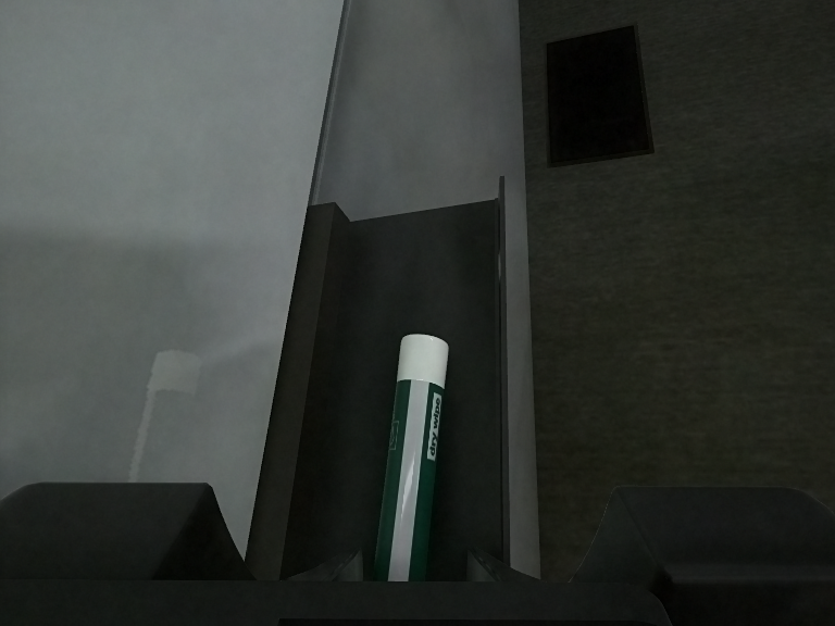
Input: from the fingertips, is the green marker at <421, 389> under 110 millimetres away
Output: yep
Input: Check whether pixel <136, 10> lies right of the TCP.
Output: nope
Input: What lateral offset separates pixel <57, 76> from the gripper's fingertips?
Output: left: 7.9 centimetres
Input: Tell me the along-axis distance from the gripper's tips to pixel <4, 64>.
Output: 0.9 centimetres
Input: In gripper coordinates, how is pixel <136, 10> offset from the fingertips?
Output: left: 7.4 centimetres / up: 14.3 centimetres / forward: 5.3 centimetres
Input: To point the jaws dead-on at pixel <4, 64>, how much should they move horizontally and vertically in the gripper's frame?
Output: left: 8.2 centimetres / up: 13.0 centimetres
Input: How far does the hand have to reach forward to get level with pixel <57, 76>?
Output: 2.0 centimetres
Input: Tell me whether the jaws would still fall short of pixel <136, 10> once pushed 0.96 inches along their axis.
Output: yep
